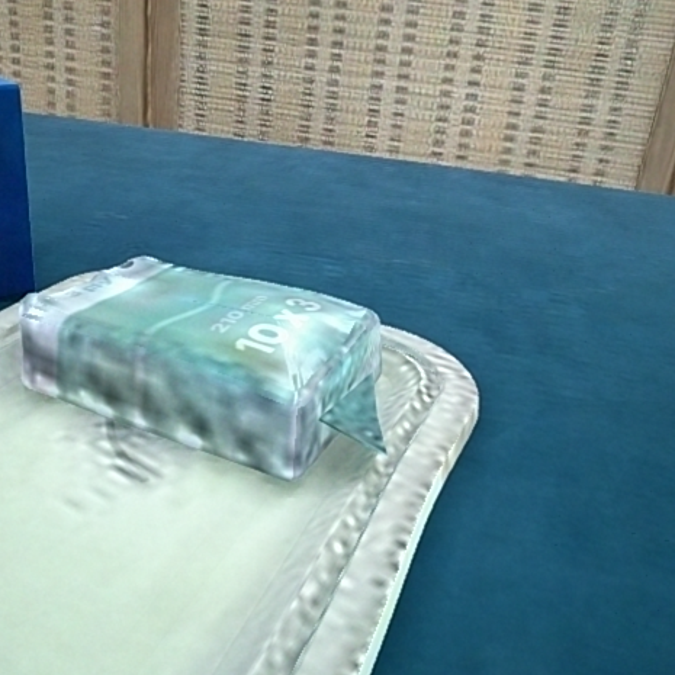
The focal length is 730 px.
1. Distance of the spot at 122,488 from the lens in inches? Number only.
6
2. How much more distant than the green tissue packet seen at 119,347 is the spot at 61,93 in inches? Number only.
21
3. Camera distance of the spot at 64,428 in inches? Number only.
6
4. From the camera's viewpoint, is the spot at 97,246 closer in than the spot at 25,527? Reply YES or NO.
NO
